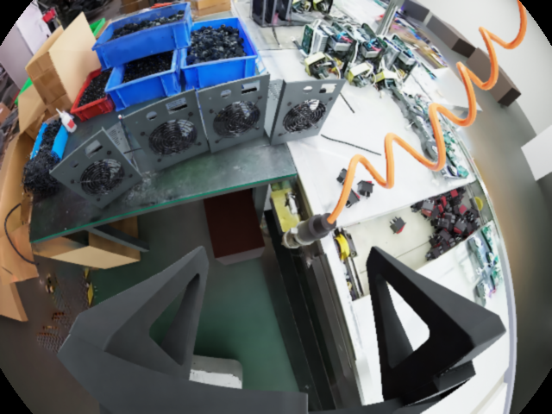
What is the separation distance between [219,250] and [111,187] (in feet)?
1.590

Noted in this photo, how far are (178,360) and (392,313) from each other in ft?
0.340

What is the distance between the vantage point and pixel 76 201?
1.152ft

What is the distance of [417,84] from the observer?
593 millimetres

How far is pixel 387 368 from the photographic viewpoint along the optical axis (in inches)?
2.85

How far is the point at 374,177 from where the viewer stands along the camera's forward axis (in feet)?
0.832

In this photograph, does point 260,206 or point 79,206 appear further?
point 260,206

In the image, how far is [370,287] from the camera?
0.104m

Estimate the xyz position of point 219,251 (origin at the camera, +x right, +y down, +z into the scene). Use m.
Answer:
(-0.204, 0.161, 0.768)

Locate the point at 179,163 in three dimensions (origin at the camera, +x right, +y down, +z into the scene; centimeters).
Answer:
(-19.4, -8.8, 40.9)

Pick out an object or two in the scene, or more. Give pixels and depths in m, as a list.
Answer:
- grey panel [235,118]: 0.362 m
- orange coiled air hose [360,159]: 0.246 m
- dark red box [225,233]: 0.793 m

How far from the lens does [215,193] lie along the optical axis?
416 millimetres

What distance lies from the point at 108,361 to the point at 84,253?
96.3 centimetres

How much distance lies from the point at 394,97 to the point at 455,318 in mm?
731

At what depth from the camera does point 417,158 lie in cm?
23.4

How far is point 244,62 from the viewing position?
451mm

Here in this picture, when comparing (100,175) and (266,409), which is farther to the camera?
(100,175)

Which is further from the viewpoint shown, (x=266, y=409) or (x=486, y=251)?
(x=486, y=251)
